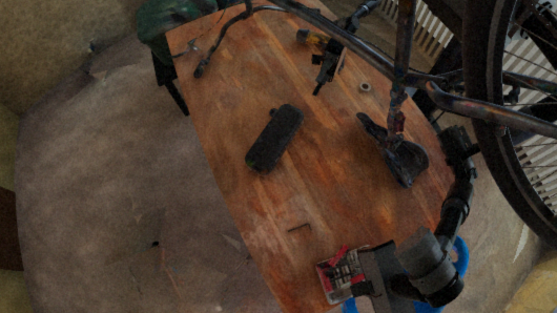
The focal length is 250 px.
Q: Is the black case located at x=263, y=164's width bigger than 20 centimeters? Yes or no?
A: No.
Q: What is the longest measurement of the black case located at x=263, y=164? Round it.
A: Approx. 22 centimeters.
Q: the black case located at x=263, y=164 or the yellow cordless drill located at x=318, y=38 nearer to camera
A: The black case.
